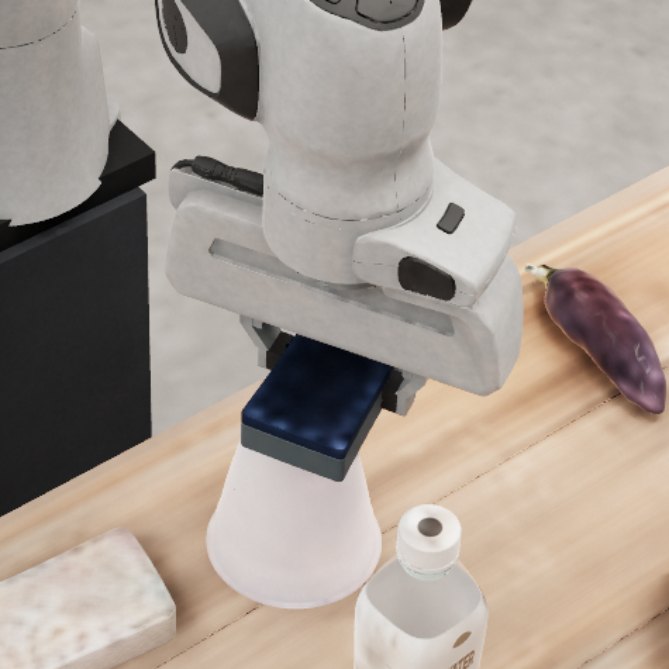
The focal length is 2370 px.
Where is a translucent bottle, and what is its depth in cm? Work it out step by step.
Position in the image: (424, 658)
Edge pixels: (354, 634), (484, 642)
Apparent span = sqrt((484 - 354)**2 + (642 - 634)**2) = 130 px
Physical span ~ 6.7 cm
Depth = focal length * physical span / apparent span = 2370 * 6.7 / 130 = 122.1 cm
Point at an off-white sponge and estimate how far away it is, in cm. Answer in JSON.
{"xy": [120, 590], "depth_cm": 138.2}
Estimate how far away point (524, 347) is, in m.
1.588
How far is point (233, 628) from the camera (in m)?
1.398
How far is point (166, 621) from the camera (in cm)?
137.2
